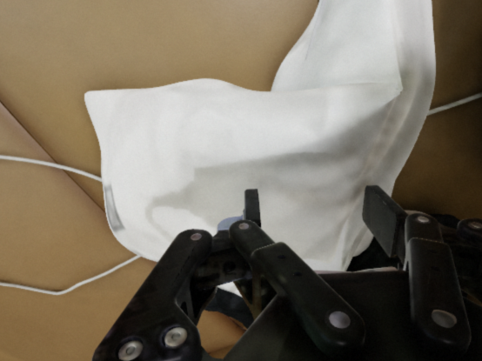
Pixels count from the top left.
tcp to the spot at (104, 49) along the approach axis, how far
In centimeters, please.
9.9 cm along the approach axis.
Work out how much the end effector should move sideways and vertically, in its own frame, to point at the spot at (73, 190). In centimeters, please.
Move 21.1 cm to the left and 4.7 cm down.
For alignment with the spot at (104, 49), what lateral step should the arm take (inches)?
Best guess: 5.7 in to the left.
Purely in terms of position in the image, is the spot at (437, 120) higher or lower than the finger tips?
The spot at (437, 120) is higher in the image.
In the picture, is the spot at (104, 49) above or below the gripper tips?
The spot at (104, 49) appears above the gripper tips in the picture.
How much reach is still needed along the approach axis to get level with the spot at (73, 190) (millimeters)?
124 mm more.
